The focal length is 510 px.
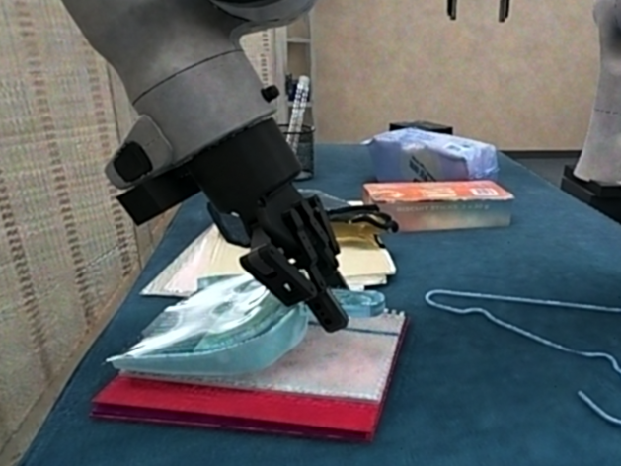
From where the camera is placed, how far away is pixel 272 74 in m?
1.359

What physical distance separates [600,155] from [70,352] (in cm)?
98.5

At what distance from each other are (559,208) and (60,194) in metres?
0.768

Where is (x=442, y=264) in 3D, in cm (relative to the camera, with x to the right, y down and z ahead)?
(17.8, 4.1, 65.3)

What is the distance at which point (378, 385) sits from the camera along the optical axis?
0.405 m

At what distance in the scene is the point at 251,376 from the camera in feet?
1.413

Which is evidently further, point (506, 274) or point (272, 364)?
point (506, 274)

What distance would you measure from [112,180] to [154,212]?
0.141 ft

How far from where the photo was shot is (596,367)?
42.1cm

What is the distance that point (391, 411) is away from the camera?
0.396 meters

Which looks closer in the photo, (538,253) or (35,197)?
(538,253)

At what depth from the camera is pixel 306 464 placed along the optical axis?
35.5 cm

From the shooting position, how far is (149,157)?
0.405 m

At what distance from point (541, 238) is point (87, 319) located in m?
0.684

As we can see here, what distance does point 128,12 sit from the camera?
0.362 m

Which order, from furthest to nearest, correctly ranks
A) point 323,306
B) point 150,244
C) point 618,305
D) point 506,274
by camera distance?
point 150,244
point 506,274
point 618,305
point 323,306

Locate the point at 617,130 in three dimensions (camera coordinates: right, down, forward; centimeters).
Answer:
(60.7, -20.7, 91.1)
